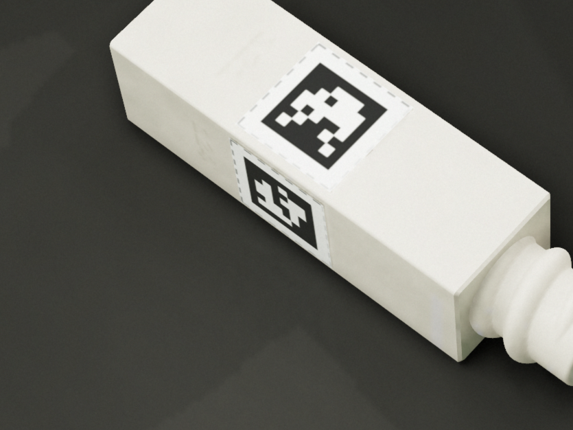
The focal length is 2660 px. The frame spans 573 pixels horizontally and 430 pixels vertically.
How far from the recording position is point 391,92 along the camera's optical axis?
572mm

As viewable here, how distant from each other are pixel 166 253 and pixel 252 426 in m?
0.048

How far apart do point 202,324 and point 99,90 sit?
0.221 ft

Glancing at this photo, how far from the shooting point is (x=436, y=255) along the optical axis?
0.551 meters

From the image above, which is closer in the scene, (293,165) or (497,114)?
(293,165)

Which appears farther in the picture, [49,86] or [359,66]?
[49,86]

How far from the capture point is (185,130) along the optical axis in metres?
0.589

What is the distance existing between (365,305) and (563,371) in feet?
0.174

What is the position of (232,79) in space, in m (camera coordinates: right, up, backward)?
(-0.012, 0.029, -0.577)

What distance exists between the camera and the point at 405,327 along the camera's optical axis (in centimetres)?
57.9

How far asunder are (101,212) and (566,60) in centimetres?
11.2

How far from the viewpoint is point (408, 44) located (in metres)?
0.617

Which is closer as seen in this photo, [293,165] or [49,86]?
[293,165]

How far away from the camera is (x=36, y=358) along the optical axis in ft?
1.913

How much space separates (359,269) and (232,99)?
0.150 feet

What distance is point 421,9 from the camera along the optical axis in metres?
0.621

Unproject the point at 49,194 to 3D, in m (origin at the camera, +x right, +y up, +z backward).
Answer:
(-0.054, 0.005, -0.604)

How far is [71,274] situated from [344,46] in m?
0.084

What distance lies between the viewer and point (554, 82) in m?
0.608

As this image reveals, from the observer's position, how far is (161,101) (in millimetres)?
587

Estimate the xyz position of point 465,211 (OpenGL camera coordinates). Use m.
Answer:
(0.037, 0.001, -0.556)
